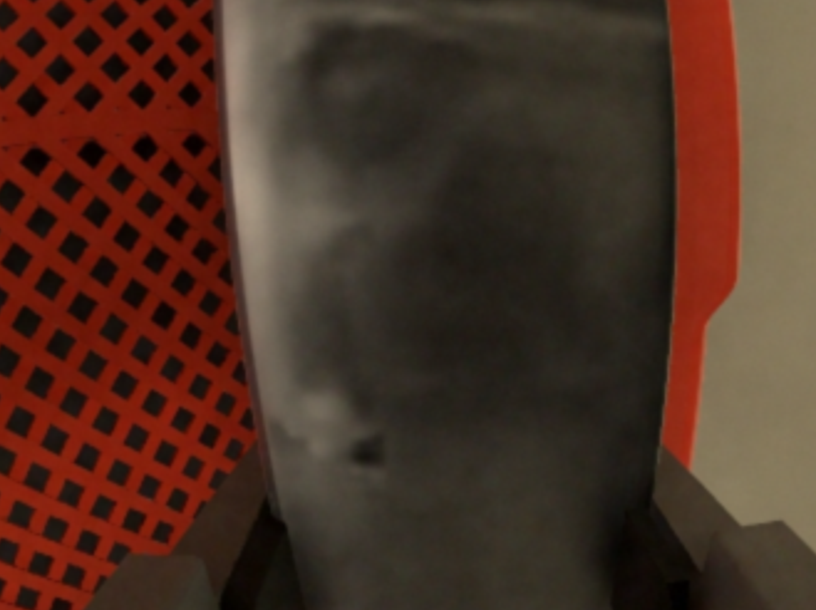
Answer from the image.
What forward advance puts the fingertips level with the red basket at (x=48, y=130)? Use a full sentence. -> The forward offset of the red basket at (x=48, y=130) from the gripper's fingertips along the gripper's axis is 17 mm.
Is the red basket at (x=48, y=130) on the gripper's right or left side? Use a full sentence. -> To reach the red basket at (x=48, y=130), the hand has to go left.
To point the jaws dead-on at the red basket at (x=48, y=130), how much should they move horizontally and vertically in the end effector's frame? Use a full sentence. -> To line the gripper up with the red basket at (x=48, y=130) in its own frame, it should move 74 mm to the left and 52 mm up.
